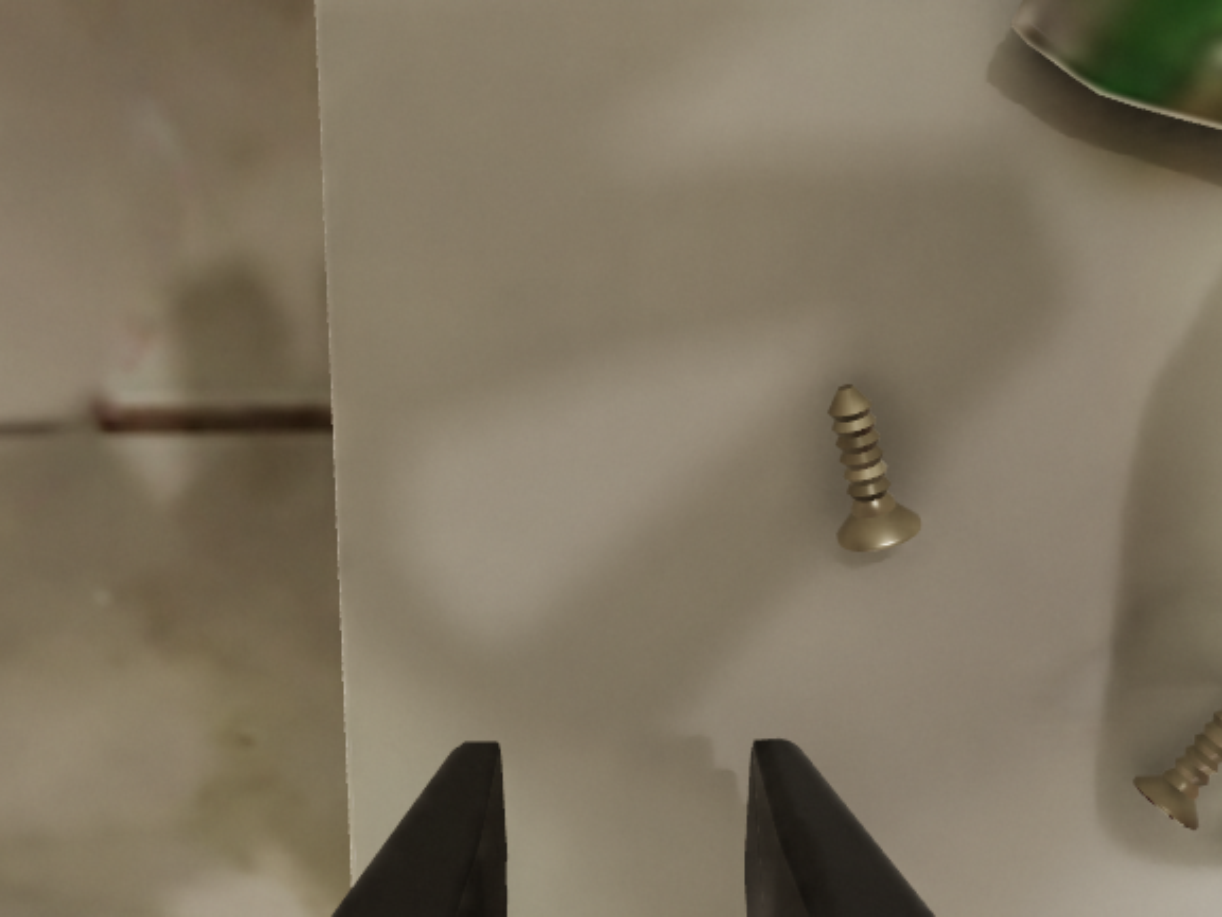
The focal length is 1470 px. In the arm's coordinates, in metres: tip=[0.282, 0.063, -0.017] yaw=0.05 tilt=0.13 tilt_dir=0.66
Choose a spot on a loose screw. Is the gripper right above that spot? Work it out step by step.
Loose screw: at (877, 523)
Spot straight below the gripper: (584, 568)
Gap right in the picture ≈ 0.026 m
Gap up in the picture ≈ 0.007 m
Picture right, in the arm's axes = (cos(yaw), sin(yaw)) = (cos(0.05), sin(0.05)) = (0.999, 0.050)
Picture up, in the arm's axes = (-sin(yaw), cos(yaw)) = (-0.050, 0.999)
Move = gap right · picture right + gap up · picture up = 0.026 · (0.999, 0.050) + 0.007 · (-0.050, 0.999) = (0.026, 0.008) m
Target = tip + move = (0.282, 0.063) + (0.026, 0.008) = (0.308, 0.071) m
Length of the move = √(0.026² + 0.008²) = 0.027 m
Lined up (within 0.02 m)? 0.027 ≥ 0.02, so no
